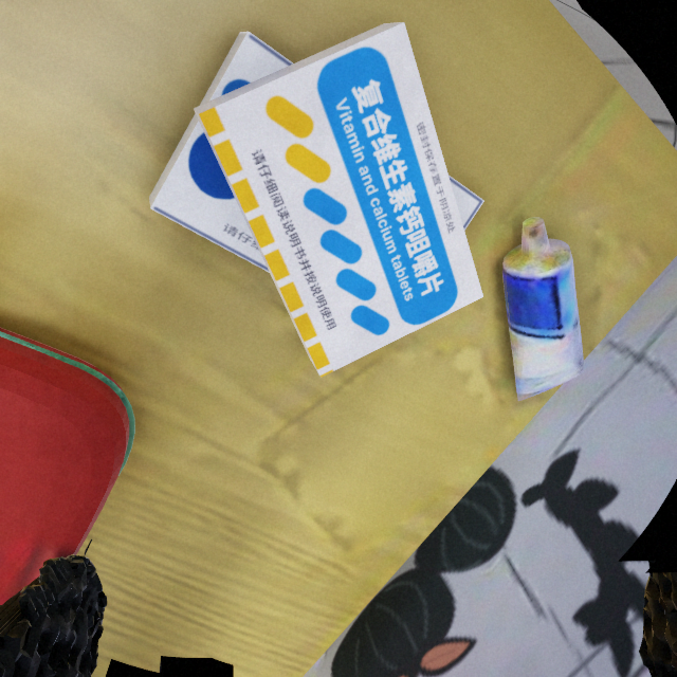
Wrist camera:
TCP vertical move in camera frame for the spot at column 357, row 66:
up
remaining stroke from the jaw tips to the spot at column 363, row 231:
18 centimetres
